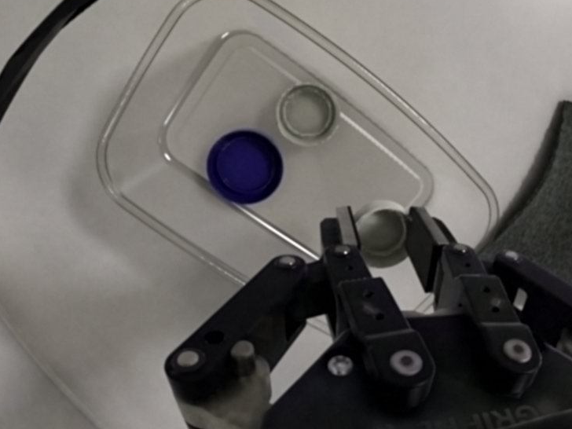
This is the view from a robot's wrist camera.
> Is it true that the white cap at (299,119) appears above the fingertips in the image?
yes
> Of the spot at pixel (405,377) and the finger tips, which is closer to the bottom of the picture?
the spot at pixel (405,377)
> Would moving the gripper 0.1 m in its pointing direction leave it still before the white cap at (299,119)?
no
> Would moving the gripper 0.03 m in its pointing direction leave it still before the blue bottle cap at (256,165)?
yes
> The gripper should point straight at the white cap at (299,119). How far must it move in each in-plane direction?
left 0.036 m, up 0.040 m
